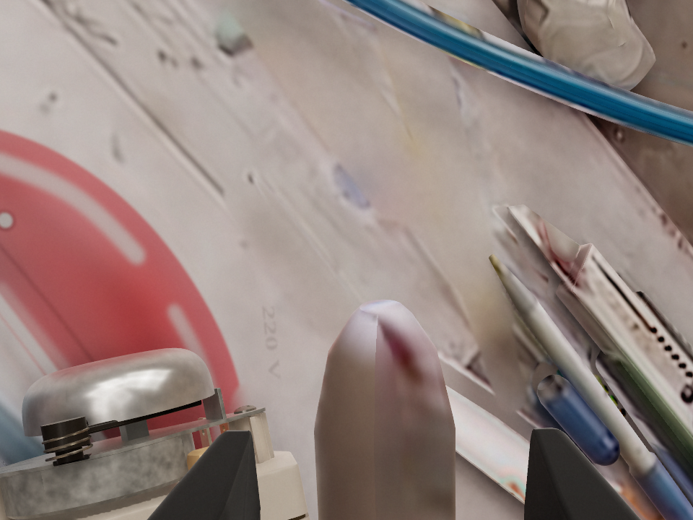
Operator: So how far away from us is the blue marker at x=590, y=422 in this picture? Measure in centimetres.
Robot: I'd say 31.4 cm.
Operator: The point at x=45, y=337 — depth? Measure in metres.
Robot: I'd estimate 0.260 m.
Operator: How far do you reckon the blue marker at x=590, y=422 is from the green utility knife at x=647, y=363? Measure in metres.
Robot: It comes to 0.030 m.
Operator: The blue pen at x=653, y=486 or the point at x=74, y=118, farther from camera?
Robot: Farther: the blue pen at x=653, y=486
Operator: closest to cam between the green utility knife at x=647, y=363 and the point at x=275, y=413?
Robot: That would be the point at x=275, y=413.
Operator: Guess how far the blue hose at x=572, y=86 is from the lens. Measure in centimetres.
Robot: I'd say 30.5 cm.
